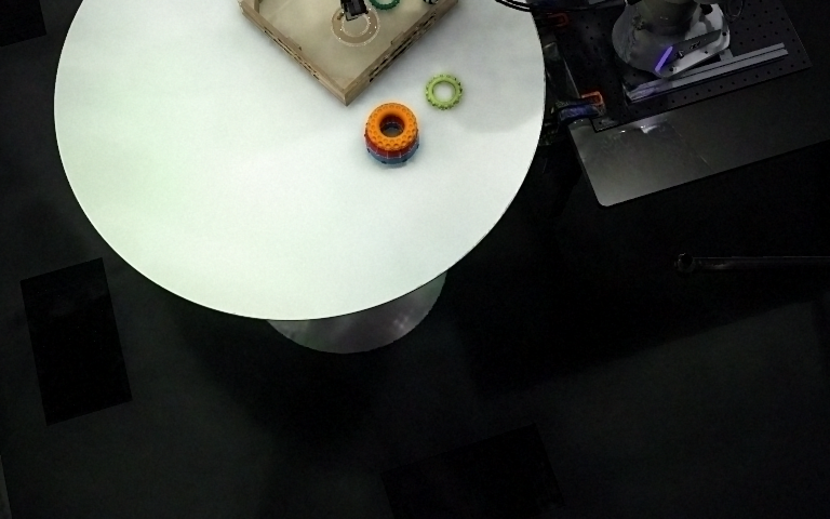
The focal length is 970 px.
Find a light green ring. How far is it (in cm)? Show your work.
Position in the image: (438, 104)
Opposite edges: (427, 91), (461, 91)
Span in the image = 461 - 427 = 34 px
Physical span ≈ 6.3 cm
Distance = focal length * physical span / span in the image = 970 * 6.3 / 34 = 179.7 cm
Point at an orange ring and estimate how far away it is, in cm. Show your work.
Position in the image: (373, 130)
Opposite edges: (366, 126), (416, 126)
Span in the image = 416 - 366 = 50 px
Physical span ≈ 8.8 cm
Distance = focal length * physical span / span in the image = 970 * 8.8 / 50 = 170.7 cm
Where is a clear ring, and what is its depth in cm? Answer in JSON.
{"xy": [347, 40], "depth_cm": 165.3}
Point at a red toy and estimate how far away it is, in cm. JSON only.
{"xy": [376, 150], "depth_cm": 171.3}
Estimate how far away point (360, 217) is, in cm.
173.1
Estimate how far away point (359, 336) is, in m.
2.738
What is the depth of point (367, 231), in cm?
172.3
